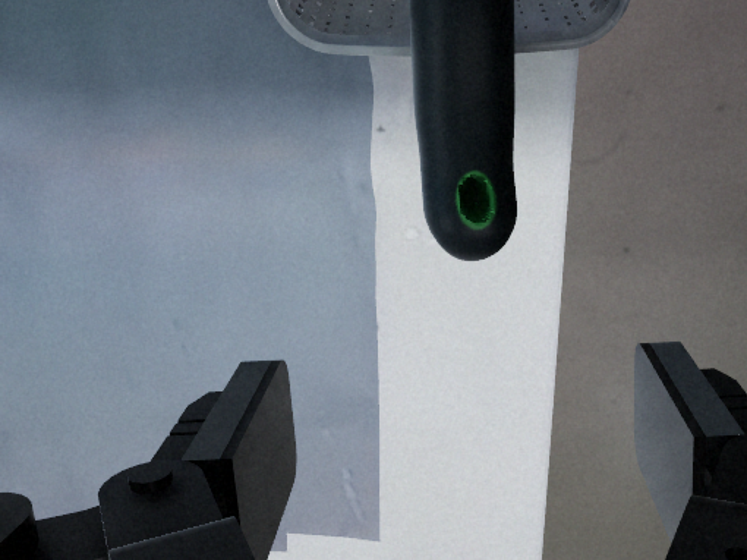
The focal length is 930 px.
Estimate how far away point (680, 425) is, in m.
0.125
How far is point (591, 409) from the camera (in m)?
1.384
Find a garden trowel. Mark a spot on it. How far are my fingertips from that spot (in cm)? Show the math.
Where the fingertips would meet: at (463, 410), depth: about 15.4 cm
Garden trowel: at (454, 181), depth: about 23.1 cm
Forward = object depth - fingertip depth = 23.1 - 15.4 = 7.7 cm
Right of the fingertips: about -0.3 cm
Down from the fingertips: about -4.5 cm
Distance = sqrt(forward^2 + right^2 + down^2) = sqrt(7.7^2 + (-0.3)^2 + (-4.5)^2) = 8.9 cm
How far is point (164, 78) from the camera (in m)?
0.322
